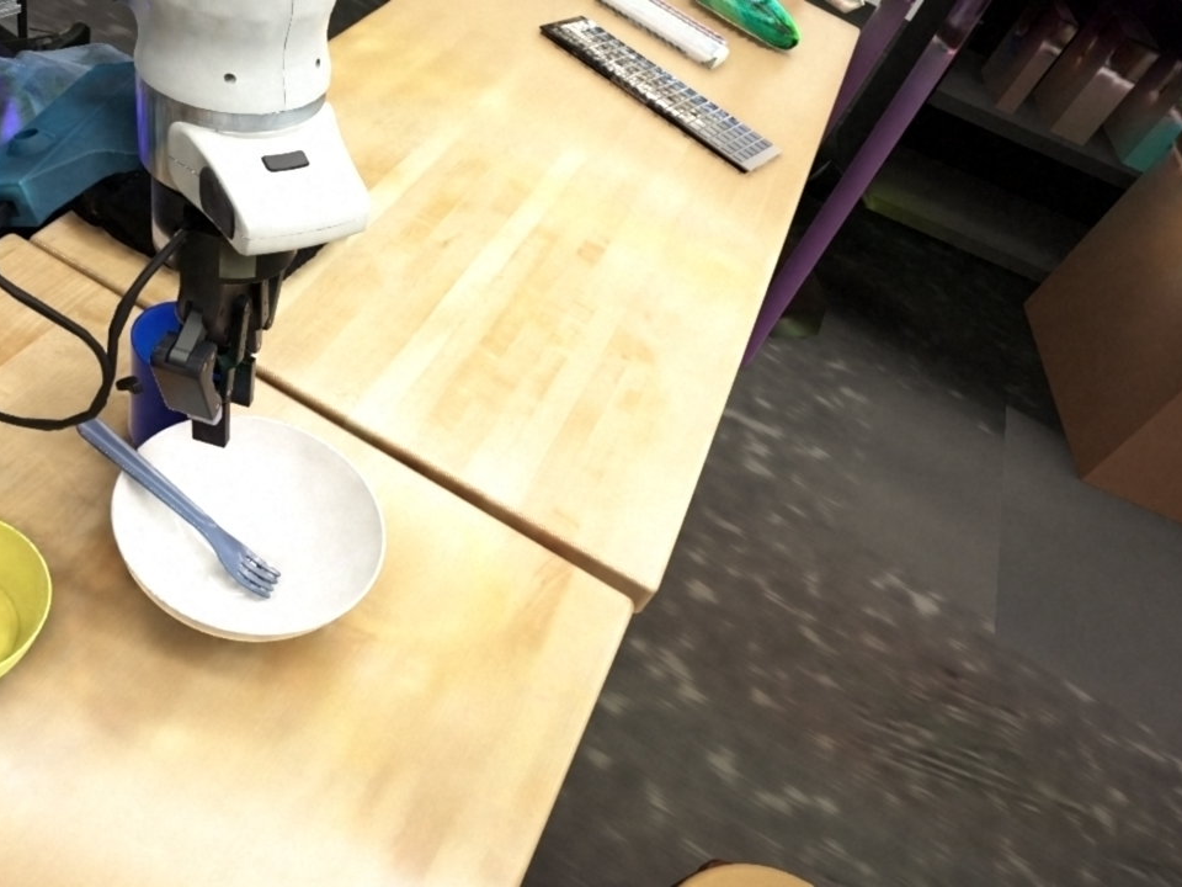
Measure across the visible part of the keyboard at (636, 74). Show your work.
Physical size ~ 35.9 cm
Endpoints: (558, 20), (764, 163)
Size in pixels = sqrt((764 - 558)**2 + (163 - 20)**2) = 251 px
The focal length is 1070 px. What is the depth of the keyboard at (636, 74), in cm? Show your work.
Distance from the camera = focal length * physical size / size in pixels = 1070 * 35.9 / 251 = 153.0 cm
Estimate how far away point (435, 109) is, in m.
1.267
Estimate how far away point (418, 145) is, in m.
1.200
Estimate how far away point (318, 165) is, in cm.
48.2
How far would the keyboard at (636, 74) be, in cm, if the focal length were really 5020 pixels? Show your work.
Distance from the camera = focal length * physical size / size in pixels = 5020 * 35.9 / 251 = 718.0 cm
